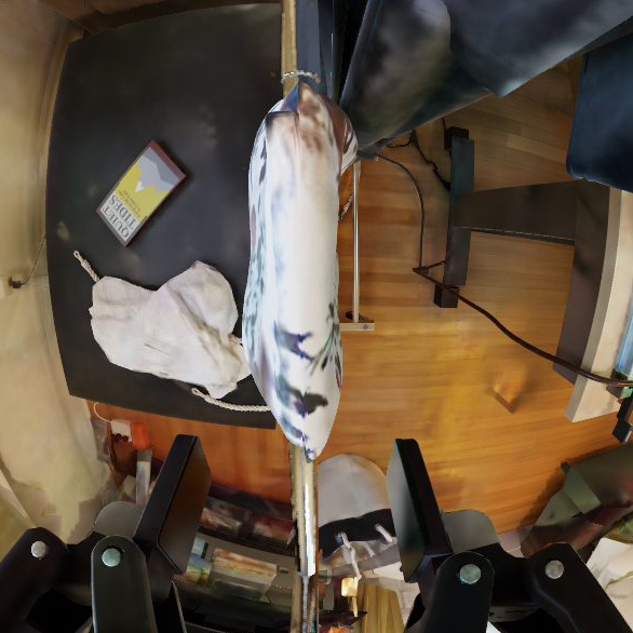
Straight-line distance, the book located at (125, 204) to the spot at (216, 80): 29 centimeters.
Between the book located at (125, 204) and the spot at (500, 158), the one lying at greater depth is the spot at (500, 158).
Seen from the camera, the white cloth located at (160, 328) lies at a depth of 55 centimeters.
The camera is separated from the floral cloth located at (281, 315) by 16 centimeters.
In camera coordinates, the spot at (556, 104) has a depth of 79 centimeters.
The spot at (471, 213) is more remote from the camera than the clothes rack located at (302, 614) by 57 centimeters.
